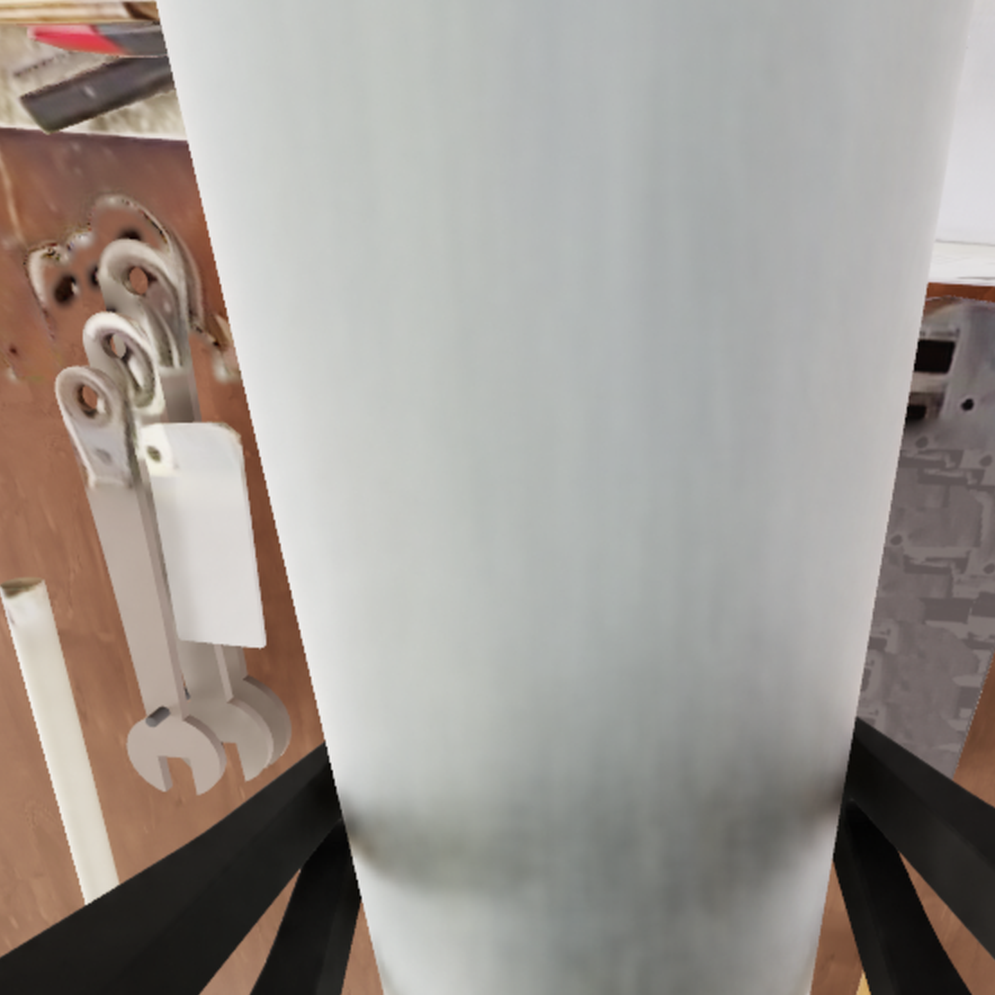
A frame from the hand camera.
> How far does the utility knife seen at (105, 40) sit from the gripper fingertips? Round it.
Approx. 30 cm.
